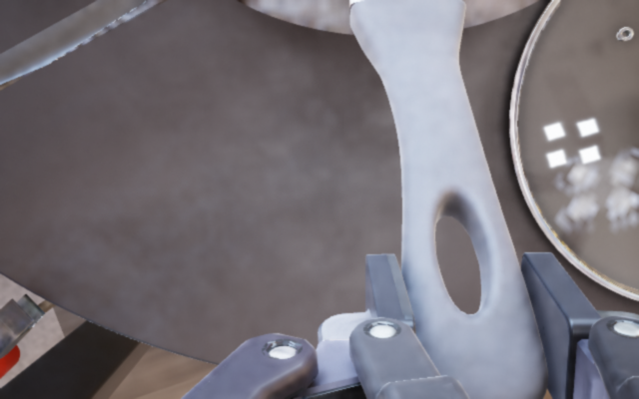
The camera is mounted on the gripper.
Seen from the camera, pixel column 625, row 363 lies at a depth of 10.8 cm.
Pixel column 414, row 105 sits 19.3 cm from the camera.
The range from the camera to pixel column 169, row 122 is 47.9 cm.
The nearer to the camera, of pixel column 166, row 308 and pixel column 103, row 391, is pixel column 166, row 308.
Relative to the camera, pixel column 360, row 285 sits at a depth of 48.9 cm.
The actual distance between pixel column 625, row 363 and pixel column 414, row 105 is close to 10.3 cm.
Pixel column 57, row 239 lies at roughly 48.7 cm from the camera.
